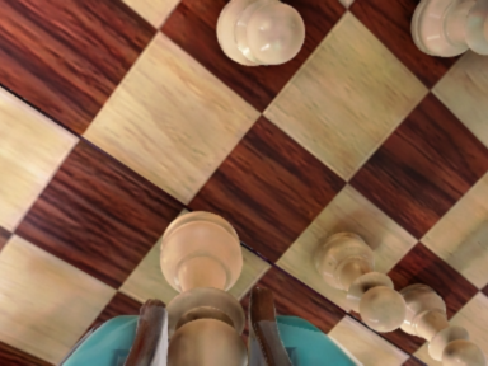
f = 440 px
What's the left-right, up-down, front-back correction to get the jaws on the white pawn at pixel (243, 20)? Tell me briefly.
The fingertips need to go 0.2 cm to the left, 3.8 cm up and 3.4 cm forward.

